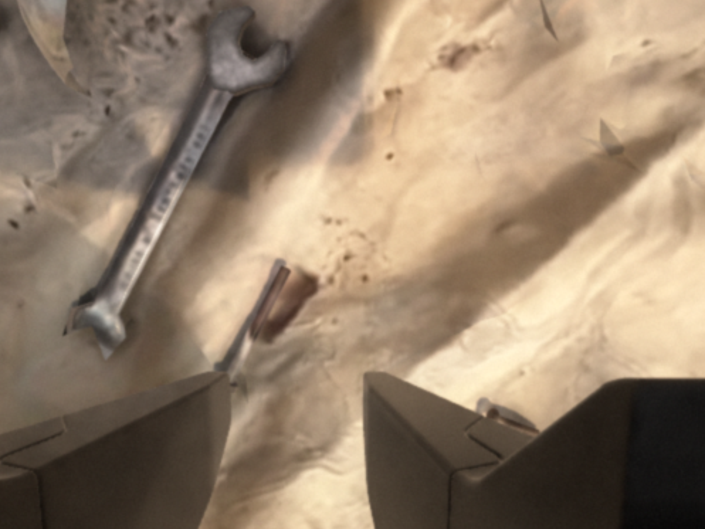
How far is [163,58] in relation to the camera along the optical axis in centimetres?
16.9

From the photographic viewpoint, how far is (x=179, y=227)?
16.9cm

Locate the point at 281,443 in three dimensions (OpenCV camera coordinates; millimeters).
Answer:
(-24, 59, 160)

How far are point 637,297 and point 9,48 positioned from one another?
0.733ft

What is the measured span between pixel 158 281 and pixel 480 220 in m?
0.114

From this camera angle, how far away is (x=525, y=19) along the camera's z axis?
169 mm

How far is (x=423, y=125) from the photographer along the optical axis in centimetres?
16.9

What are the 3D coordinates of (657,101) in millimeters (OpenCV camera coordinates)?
(96, -52, 159)

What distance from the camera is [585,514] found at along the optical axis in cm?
2.3

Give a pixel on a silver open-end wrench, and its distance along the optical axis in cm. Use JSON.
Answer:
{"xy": [202, 118], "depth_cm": 16.3}

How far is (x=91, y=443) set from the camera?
0.156 ft

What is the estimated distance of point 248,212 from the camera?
17.0cm

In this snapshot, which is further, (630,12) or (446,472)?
(630,12)

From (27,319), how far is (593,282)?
193 millimetres

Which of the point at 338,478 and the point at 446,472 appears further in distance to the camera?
the point at 338,478

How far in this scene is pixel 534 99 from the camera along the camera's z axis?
16.9cm

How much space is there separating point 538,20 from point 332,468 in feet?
0.541

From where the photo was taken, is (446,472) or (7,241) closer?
(446,472)

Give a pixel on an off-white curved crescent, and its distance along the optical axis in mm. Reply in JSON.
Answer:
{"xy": [39, 0], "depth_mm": 140}
